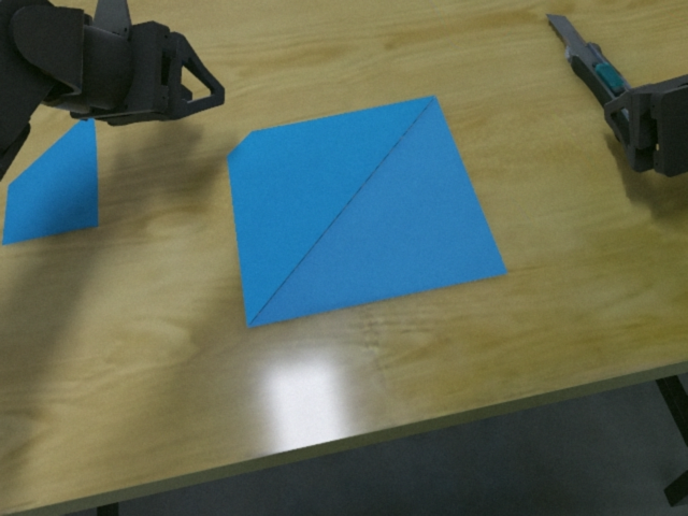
Seen from the camera, the blue paper sheet near (304, 171) lies at a depth of 630 mm.
Measured in 3D, the distance from point (325, 45) to the blue paper sheet near (304, 171) is 172 mm.
Of point (248, 511) and point (238, 350), the more distant from the viewpoint is point (248, 511).
The depth of point (631, 398) is 1266 mm.
The z-distance from the camera to point (501, 278) is 559 mm.
Between point (238, 350) and point (631, 398), the distance is 963 mm.
Point (403, 219) has a depth from the camera of 594 mm.
